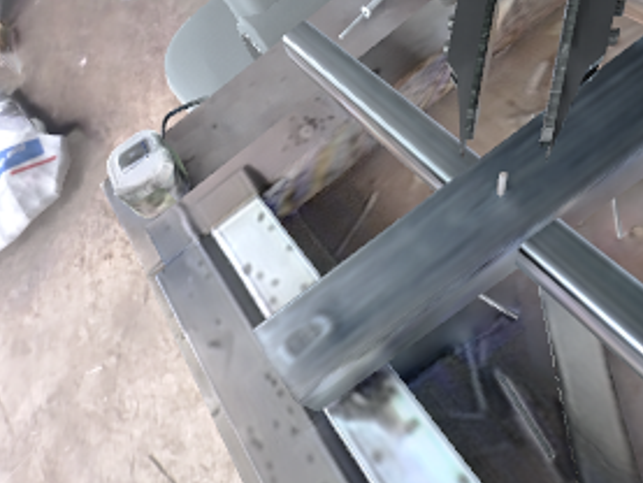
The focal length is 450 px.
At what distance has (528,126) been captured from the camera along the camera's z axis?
210 mm

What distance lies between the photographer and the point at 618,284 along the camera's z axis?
0.588ft

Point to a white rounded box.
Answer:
(145, 170)

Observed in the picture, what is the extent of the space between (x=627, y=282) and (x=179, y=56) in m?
1.185

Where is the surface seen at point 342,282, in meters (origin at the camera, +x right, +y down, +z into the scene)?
(0.007, 0.019, 0.200)

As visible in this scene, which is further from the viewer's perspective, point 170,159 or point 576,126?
point 170,159

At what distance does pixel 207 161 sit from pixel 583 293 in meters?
0.283

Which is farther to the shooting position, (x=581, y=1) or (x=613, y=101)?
(x=613, y=101)

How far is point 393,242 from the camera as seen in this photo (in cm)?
20.2

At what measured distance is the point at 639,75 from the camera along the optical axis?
8.15 inches

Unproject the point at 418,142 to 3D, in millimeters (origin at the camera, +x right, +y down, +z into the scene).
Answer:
(44, -46, 230)

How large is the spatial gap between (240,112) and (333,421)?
10.57 inches

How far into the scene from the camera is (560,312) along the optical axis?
251 millimetres

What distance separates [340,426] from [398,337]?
5.5 centimetres

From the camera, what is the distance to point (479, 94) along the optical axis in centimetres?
18.4

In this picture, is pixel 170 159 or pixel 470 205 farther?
pixel 170 159

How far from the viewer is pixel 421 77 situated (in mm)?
309

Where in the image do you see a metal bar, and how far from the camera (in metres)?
(314, 140), 0.297 metres

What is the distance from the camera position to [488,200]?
0.653 ft
